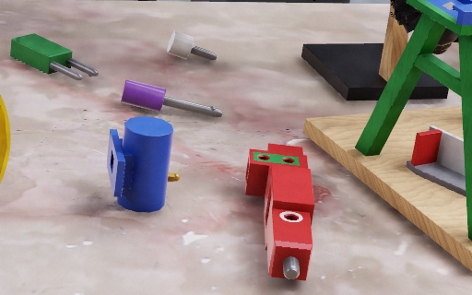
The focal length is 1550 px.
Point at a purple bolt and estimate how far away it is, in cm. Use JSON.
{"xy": [136, 92], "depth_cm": 96.7}
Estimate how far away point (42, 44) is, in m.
1.021
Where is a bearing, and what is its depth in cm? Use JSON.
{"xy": [142, 147], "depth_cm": 82.7}
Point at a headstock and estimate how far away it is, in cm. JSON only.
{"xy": [292, 203], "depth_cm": 81.0}
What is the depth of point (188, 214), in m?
0.850
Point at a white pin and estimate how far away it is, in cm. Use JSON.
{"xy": [183, 47], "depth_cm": 105.9}
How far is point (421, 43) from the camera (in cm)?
86.2
